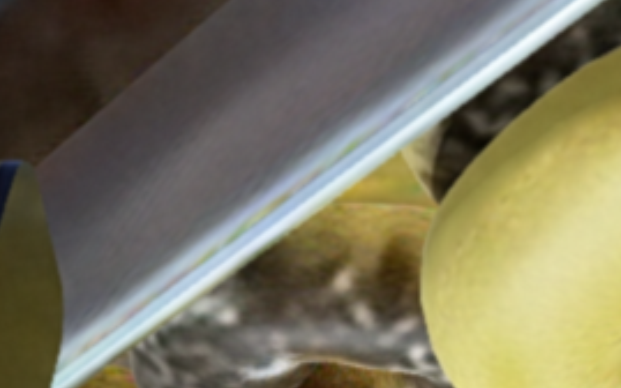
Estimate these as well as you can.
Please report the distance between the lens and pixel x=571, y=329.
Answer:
around 218 mm
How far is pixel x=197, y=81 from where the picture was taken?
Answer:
around 271 mm
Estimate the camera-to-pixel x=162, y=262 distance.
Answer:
around 239 mm
